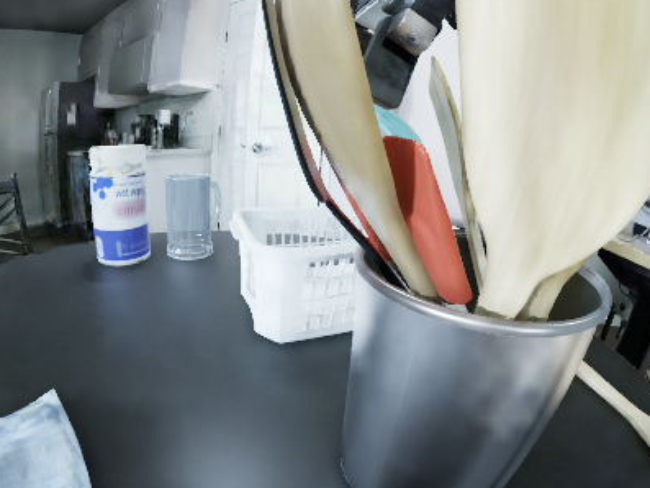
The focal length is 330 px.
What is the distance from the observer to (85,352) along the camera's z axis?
27.9 cm

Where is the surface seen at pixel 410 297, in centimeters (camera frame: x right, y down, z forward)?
(3.2, 2.0, 12.0)

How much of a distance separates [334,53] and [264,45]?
2.02 metres

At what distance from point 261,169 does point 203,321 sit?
166.1cm

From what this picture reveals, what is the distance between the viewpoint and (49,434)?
0.497 ft

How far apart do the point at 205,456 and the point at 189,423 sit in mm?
37

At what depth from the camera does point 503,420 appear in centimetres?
11.4

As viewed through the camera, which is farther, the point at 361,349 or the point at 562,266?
the point at 361,349

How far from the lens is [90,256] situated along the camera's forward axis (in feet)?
1.74

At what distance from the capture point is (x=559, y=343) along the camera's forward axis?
10.1 cm

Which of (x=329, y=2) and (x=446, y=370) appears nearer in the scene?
(x=329, y=2)

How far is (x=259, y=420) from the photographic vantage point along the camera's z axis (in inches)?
9.53

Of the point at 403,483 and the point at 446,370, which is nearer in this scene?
the point at 446,370

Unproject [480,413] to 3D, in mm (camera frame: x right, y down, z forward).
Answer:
(64, 72, 115)

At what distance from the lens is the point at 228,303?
43.0cm

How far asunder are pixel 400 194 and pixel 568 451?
0.27 meters

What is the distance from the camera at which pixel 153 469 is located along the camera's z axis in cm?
17.5
